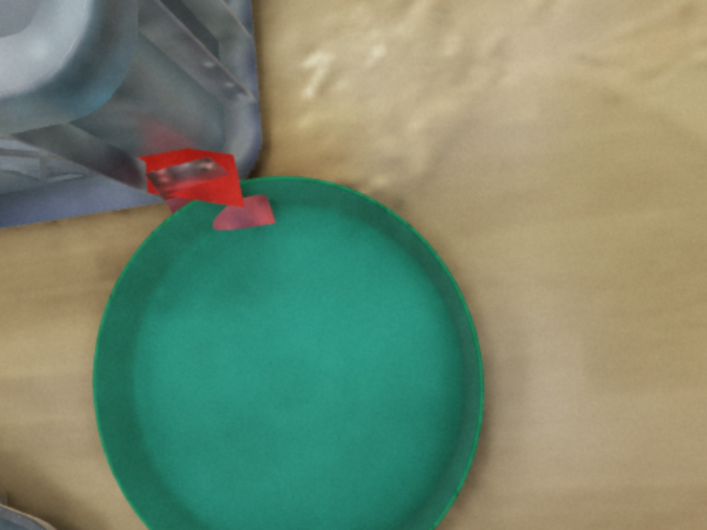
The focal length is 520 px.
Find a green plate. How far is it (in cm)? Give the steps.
Position in the image: (277, 374)
Opposite edges: (92, 385), (483, 385)
Span in the image = 483 - 92 = 391 px
True span: about 18.6 cm
Distance = focal length * true span / span in the image = 520 * 18.6 / 391 = 24.7 cm
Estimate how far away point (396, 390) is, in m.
0.237
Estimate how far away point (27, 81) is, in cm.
14.4
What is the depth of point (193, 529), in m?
0.255
